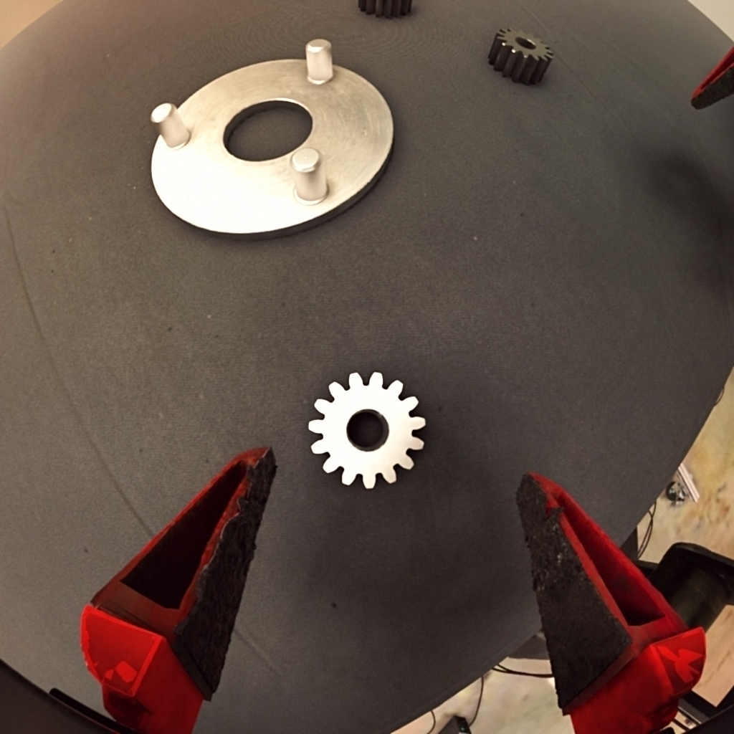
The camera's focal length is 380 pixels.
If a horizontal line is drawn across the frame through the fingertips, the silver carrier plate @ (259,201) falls above it.
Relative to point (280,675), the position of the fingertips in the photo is higher.
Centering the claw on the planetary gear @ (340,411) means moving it 0.021 m to the left and 0.003 m up.
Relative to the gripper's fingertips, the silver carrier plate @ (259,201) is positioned 0.066 m to the left, 0.082 m up and 0.097 m forward.
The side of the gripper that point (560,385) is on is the right.
